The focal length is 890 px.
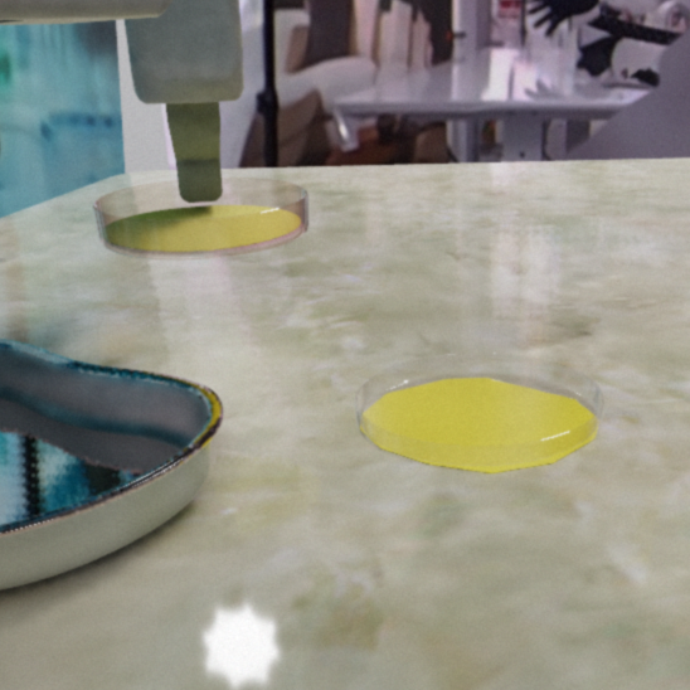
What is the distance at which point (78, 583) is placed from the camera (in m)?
0.235

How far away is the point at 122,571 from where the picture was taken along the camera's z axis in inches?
9.41

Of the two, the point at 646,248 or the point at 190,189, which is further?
the point at 646,248

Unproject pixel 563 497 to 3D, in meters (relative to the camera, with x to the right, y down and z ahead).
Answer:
(0.065, 0.046, 0.261)

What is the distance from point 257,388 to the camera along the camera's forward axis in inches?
14.21

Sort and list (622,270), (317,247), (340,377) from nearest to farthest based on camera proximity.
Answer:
(340,377) < (622,270) < (317,247)

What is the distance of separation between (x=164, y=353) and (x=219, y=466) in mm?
126

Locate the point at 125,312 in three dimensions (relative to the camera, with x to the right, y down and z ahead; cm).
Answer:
(-11.5, -1.6, 47.6)

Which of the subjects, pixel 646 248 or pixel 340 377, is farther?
pixel 646 248

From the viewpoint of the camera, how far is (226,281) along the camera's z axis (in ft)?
1.731

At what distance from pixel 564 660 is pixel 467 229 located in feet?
1.525

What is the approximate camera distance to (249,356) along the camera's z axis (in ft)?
1.306

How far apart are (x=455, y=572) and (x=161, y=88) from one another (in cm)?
17.6

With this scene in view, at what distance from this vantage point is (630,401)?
32.7 centimetres

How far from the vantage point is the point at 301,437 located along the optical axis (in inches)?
12.34

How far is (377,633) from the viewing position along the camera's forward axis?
0.206m

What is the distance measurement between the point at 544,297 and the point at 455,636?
0.934 feet
